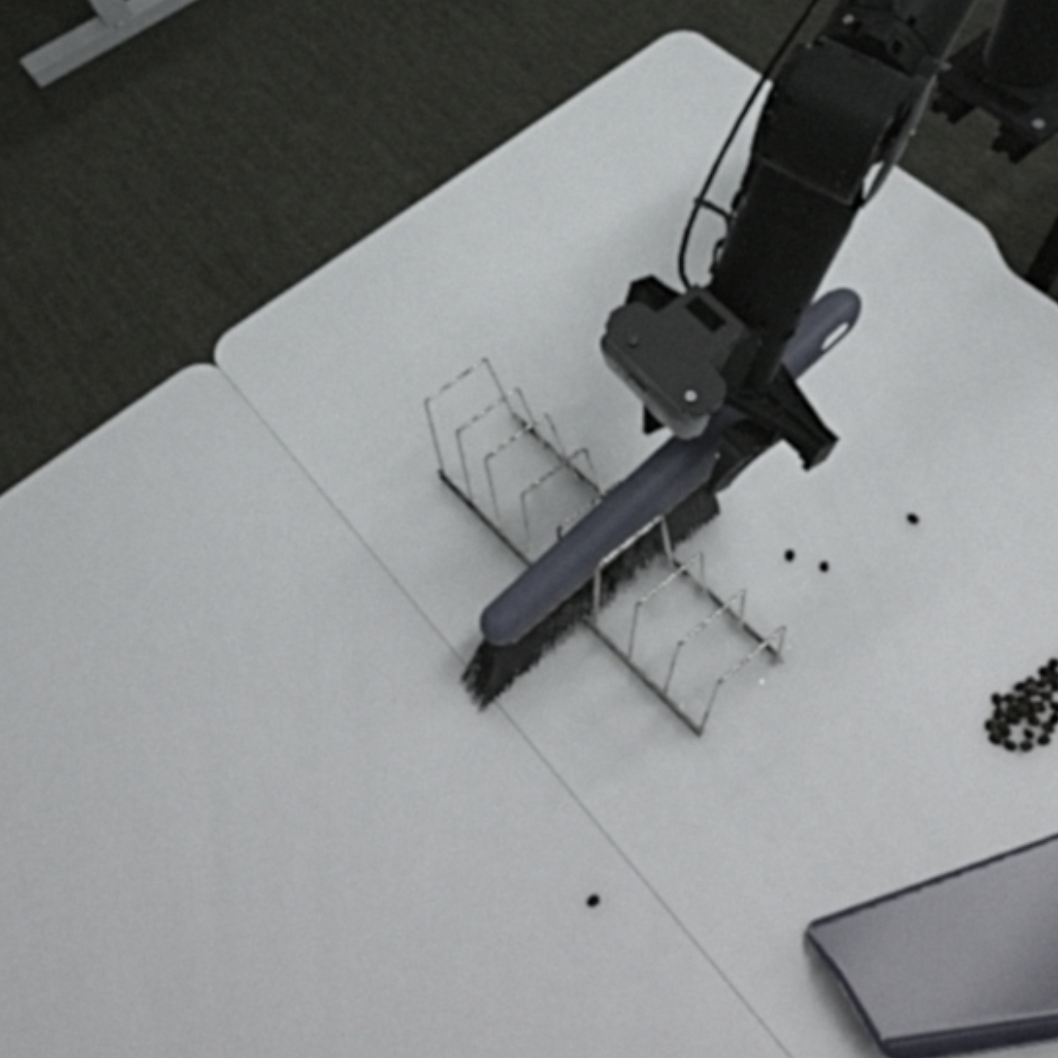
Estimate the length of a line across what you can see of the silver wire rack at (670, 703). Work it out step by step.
True size ≈ 8.5 cm
Opposite edges: (632, 671), (712, 592)
Size in the image = sqrt((712 - 632)^2 + (671 - 592)^2) = 112 px
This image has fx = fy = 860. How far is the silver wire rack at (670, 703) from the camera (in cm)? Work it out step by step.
Depth = focal length * true size / size in the image = 860 * 8.5 / 112 = 65.3 cm
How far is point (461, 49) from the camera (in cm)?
203.6
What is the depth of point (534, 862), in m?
0.590
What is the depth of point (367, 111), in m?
1.978
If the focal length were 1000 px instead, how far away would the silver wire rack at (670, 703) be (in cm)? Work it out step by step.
Depth = focal length * true size / size in the image = 1000 * 8.5 / 112 = 75.9 cm
